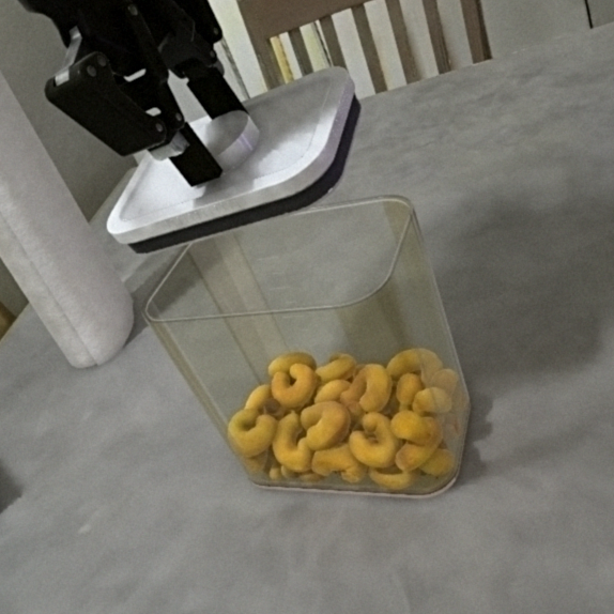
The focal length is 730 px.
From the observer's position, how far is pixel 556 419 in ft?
1.514

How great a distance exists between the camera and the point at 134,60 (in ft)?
1.162

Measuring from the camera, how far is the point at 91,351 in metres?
0.683

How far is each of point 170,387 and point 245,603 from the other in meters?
0.228

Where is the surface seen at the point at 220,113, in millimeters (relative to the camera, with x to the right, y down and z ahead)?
(-53, -118, 432)

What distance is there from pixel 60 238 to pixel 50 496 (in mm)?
221

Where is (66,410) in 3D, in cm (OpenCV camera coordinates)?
(-21.7, 9.2, 65.2)

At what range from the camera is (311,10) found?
1288 millimetres

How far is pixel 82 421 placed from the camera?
62.9 cm

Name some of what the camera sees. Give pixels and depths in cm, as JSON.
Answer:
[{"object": "white lid", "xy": [274, 173], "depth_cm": 37.0}, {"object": "clear storage container", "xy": [359, 329], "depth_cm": 36.9}, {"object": "white paper towel roll", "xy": [58, 259], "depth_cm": 63.5}]

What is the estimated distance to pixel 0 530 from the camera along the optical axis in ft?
1.824

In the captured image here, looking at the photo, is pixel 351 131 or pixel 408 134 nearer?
pixel 351 131

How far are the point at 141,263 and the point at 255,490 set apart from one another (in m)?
0.410

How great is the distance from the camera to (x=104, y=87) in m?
0.326

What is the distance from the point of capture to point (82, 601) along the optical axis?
475 millimetres

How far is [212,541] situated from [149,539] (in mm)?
49

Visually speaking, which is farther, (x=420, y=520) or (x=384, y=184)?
(x=384, y=184)

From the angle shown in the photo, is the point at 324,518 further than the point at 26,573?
No
